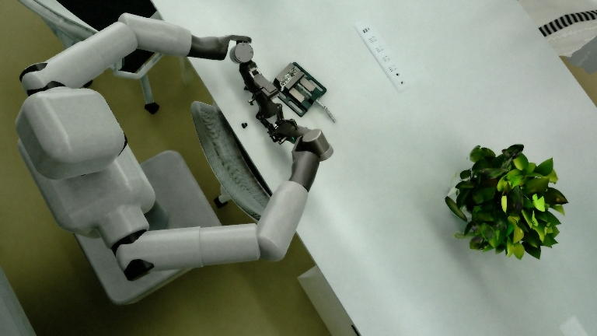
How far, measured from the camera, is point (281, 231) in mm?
1046

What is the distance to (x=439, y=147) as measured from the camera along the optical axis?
63.49 inches

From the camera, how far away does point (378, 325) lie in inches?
56.88

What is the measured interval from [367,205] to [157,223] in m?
0.770

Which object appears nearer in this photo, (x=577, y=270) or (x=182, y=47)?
(x=182, y=47)

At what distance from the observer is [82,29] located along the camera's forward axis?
4.754 ft

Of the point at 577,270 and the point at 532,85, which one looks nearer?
the point at 577,270

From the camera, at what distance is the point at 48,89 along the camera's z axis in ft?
3.463

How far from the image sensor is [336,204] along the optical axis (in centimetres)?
151.7

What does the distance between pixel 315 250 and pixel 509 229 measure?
0.570 metres

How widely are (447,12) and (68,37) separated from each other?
1.408 m

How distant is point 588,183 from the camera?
1.654 metres

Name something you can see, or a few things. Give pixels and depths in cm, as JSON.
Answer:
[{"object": "bench vise", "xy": [299, 99], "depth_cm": 155.9}, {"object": "green potted plant", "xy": [501, 180], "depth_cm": 137.0}, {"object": "white power socket strip", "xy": [377, 44], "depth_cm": 167.3}]

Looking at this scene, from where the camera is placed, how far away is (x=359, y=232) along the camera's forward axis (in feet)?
4.941

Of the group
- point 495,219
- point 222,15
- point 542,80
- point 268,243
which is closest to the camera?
point 268,243

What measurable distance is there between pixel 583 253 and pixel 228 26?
1.436 m

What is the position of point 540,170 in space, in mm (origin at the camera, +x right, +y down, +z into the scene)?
(713, 8, 1382)

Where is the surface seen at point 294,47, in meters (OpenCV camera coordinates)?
(-0.015, -0.417, 1.630)
